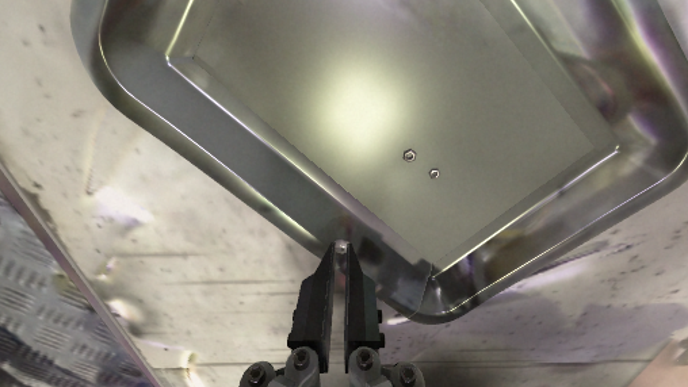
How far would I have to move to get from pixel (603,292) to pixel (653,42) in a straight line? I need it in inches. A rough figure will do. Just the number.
9
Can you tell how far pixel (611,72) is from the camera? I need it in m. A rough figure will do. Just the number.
0.13
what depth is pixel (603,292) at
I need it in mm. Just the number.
244
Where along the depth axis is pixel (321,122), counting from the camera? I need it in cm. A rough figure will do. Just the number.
16
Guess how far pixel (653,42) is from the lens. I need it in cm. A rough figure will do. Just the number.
11
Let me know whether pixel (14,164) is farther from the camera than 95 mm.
yes
